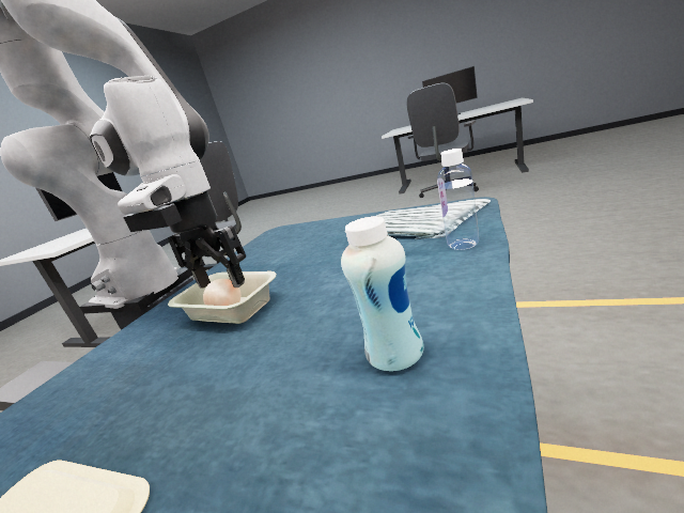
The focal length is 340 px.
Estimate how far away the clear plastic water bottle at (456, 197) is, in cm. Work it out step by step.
True size ≈ 15.0 cm
Edge pixels: (452, 165), (464, 249)
Size in the image = √((464 − 452)² + (249 − 165)²) = 85 px
Depth = focal length × true size ÷ size in the image = 340 × 15.0 ÷ 85 = 60.0 cm
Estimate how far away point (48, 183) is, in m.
0.654
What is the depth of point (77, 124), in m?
0.701
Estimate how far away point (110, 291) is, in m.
0.775
